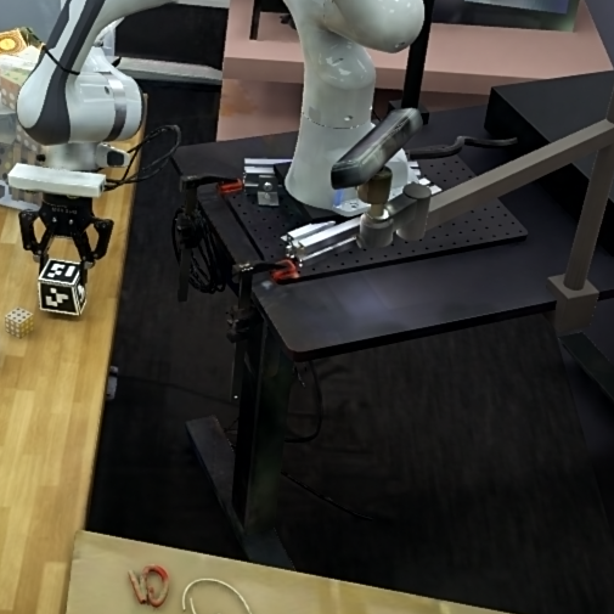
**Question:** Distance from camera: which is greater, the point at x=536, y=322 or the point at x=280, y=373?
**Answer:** The point at x=536, y=322

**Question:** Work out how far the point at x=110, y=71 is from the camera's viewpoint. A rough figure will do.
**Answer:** 1.8 m

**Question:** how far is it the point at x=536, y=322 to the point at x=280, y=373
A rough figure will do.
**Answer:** 1.2 m

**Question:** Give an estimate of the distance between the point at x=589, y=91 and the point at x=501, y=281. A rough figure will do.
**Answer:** 0.5 m

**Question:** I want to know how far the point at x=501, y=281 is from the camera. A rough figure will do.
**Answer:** 2.0 m

